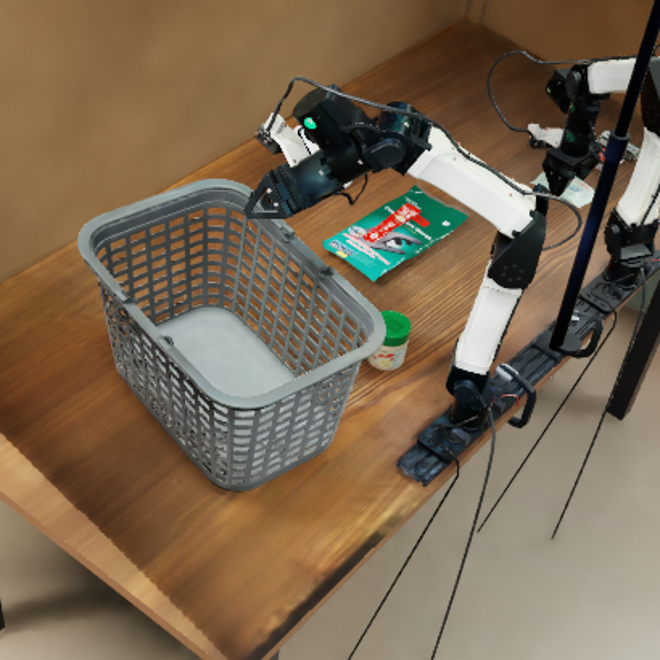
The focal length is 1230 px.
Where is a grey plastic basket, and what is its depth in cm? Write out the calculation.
Position in the image: (234, 367)
Opposite edges: (109, 210), (334, 435)
Apparent size = sqrt((334 - 109)**2 + (435 - 210)**2) = 318 px
Physical size ~ 47.7 cm
Distance = focal length * physical size / apparent size = 1230 * 47.7 / 318 = 184.5 cm
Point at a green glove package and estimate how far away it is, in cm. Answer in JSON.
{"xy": [385, 258], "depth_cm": 227.3}
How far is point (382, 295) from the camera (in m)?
2.239
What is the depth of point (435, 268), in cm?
231.5
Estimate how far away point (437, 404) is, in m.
2.085
